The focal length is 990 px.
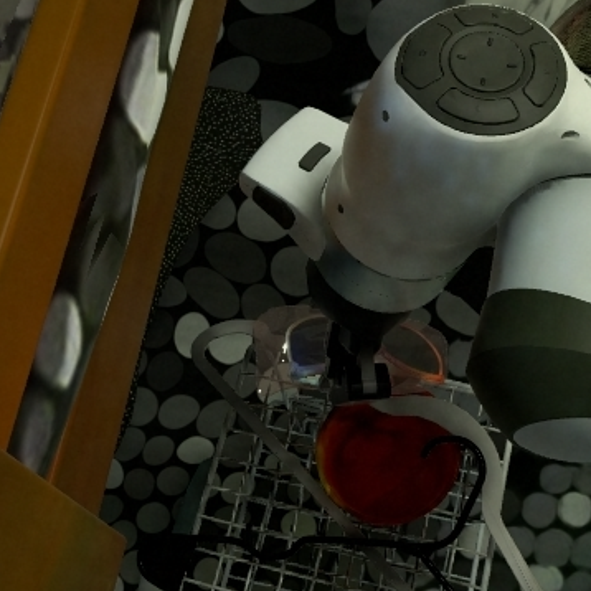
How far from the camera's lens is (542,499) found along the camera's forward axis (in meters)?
1.166

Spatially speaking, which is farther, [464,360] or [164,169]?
[464,360]

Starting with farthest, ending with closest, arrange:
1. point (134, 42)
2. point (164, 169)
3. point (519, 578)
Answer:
1. point (519, 578)
2. point (164, 169)
3. point (134, 42)

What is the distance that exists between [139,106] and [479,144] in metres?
0.185

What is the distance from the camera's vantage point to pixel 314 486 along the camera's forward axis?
2.719ft

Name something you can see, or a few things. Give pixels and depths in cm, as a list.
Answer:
- black hanger (170, 565): 83.3 cm
- white plastic hanger (439, 415): 81.7 cm

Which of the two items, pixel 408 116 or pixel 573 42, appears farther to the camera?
pixel 573 42

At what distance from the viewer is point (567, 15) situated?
108.5 centimetres

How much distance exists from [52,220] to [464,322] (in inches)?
35.80

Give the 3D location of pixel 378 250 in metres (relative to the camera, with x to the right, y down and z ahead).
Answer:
(0.042, -0.023, 0.498)

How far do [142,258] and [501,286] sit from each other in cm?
22.3

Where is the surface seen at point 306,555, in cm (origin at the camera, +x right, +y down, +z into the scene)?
(1.3, 30.5, 115.7)

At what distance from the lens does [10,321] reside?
1.253ft

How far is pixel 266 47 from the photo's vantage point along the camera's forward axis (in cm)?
139.6

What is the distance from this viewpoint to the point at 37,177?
0.386m

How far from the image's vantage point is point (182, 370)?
4.108ft

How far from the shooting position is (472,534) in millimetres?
1147
